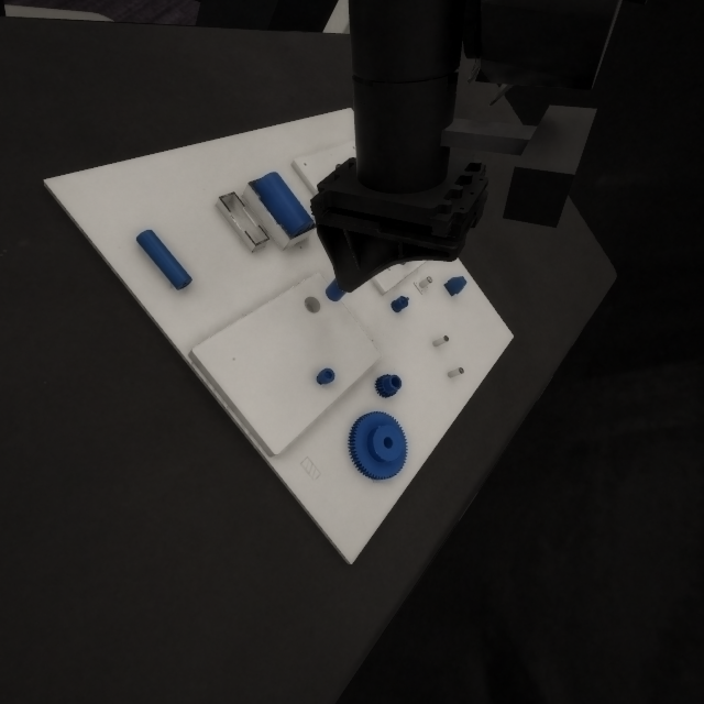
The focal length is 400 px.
Between the thin blue cylinder at (168, 261) and the thick blue cylinder at (278, 206), the nearer to the camera turns out to be the thin blue cylinder.
The distance between the camera and the point at (439, 417) comes out to 436 mm.
In this image, the depth of the large blue gear at (374, 448) is roughly 355 mm.
